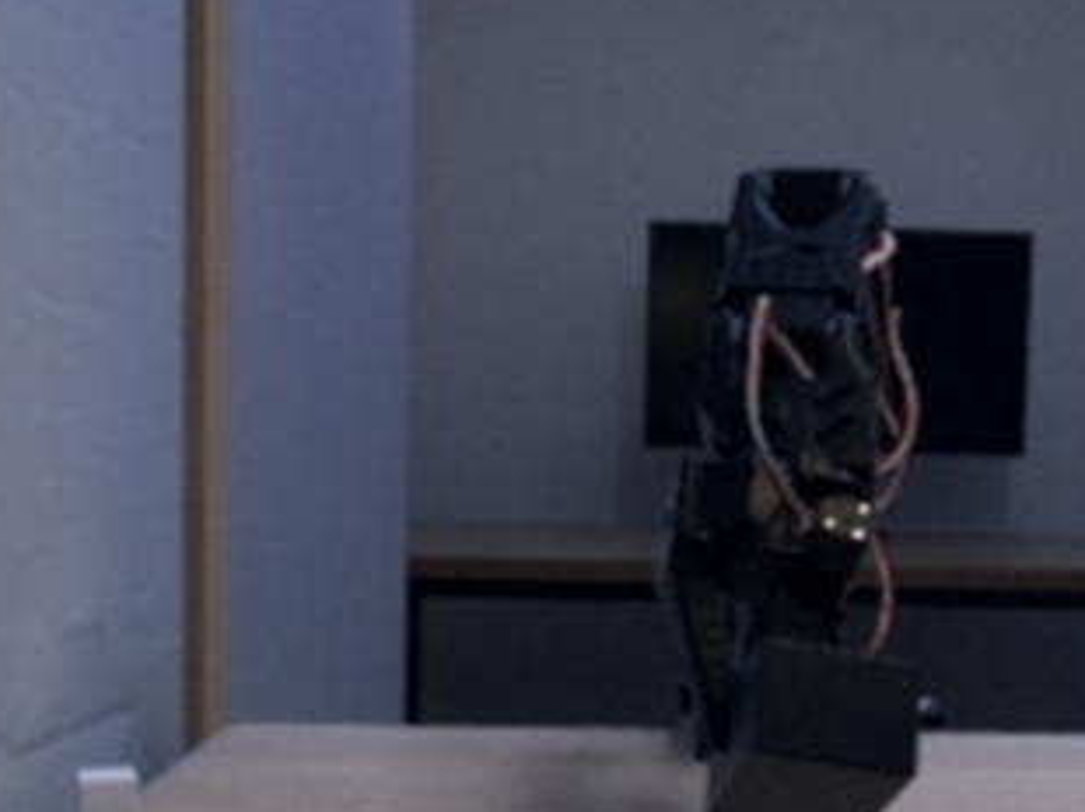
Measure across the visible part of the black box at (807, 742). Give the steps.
True size ≈ 5.9 cm
Edge pixels: (731, 730), (919, 762)
Size in pixels = sqrt((919 - 731)^2 + (762 - 730)^2) = 191 px
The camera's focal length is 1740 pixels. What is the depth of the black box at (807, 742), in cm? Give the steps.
Depth = focal length * true size / size in pixels = 1740 * 5.9 / 191 = 53.7 cm
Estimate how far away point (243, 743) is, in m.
0.802
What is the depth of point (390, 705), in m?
2.034
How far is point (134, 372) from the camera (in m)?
0.882
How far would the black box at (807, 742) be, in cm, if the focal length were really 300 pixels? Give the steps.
Depth = focal length * true size / size in pixels = 300 * 5.9 / 191 = 9.3 cm
